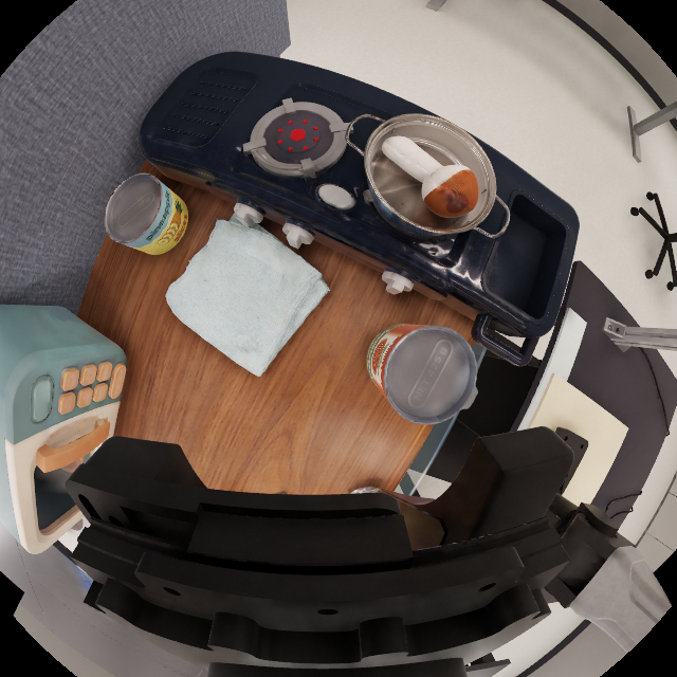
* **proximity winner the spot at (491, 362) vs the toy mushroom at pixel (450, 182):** toy mushroom at pixel (450, 182)
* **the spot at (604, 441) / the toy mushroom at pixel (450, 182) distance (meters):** 0.414
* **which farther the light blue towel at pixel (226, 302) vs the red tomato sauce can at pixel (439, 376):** light blue towel
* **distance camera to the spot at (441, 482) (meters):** 0.993
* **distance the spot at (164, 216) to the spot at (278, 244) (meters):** 0.104
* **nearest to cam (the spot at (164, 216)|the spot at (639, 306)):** spot at (164, 216)
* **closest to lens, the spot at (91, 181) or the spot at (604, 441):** spot at (91, 181)
